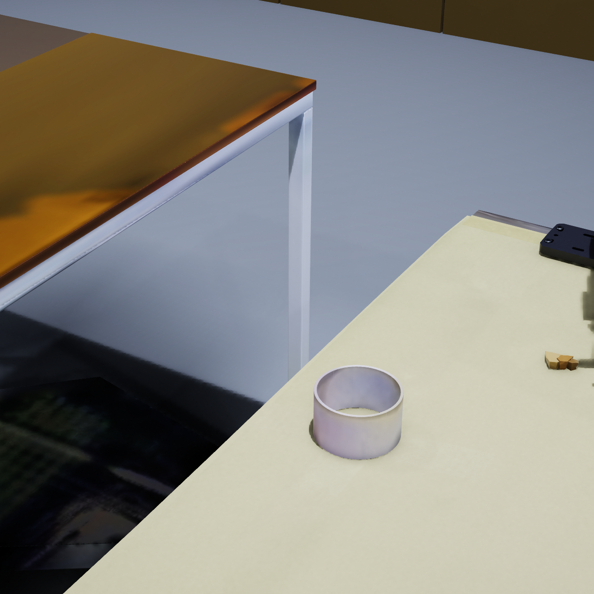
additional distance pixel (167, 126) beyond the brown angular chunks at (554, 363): 55 centimetres
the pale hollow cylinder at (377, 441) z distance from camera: 103 centimetres
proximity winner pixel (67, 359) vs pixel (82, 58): Pixel (82, 58)
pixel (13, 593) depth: 206 centimetres
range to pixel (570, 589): 90 centimetres
